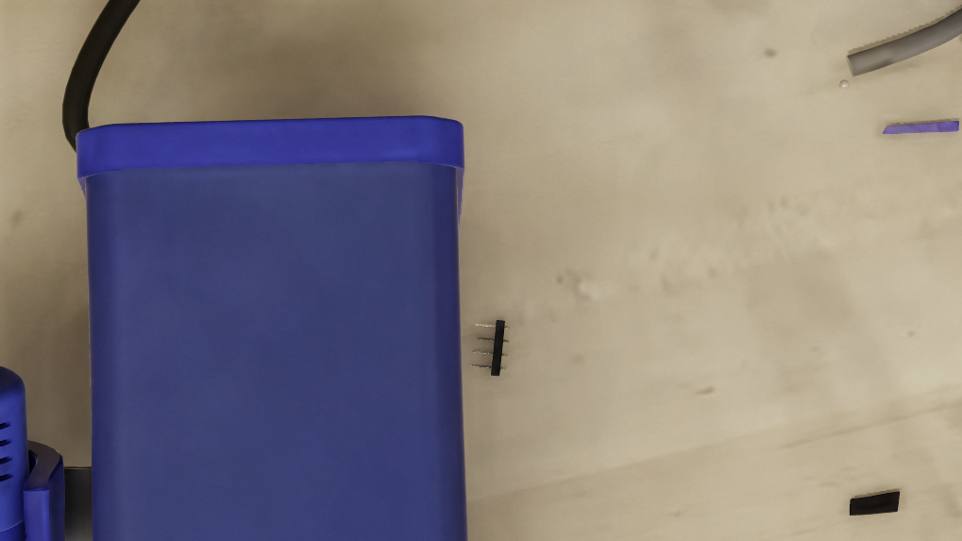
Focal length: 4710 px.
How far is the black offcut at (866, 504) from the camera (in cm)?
134.6
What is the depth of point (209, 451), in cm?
119.1
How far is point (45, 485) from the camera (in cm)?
119.8
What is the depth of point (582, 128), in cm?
135.1
